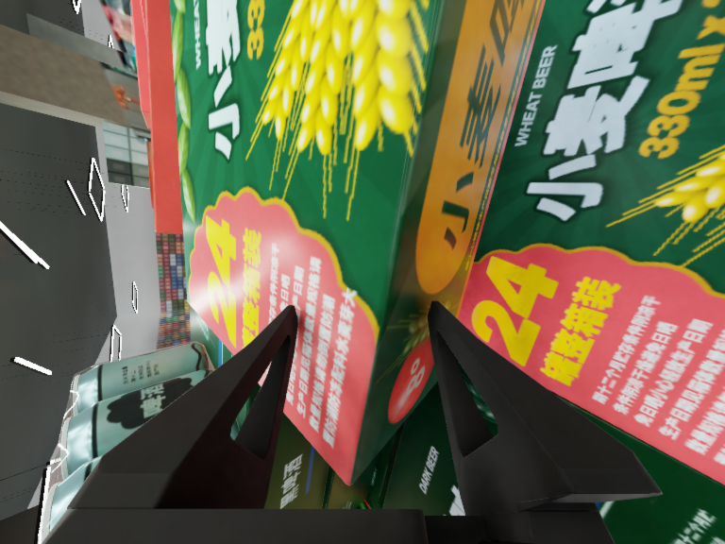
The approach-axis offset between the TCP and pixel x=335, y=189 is two centimetres.
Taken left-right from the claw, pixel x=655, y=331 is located twenty-two centimetres to the right.
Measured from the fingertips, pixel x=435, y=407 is twenty-seven centimetres away.
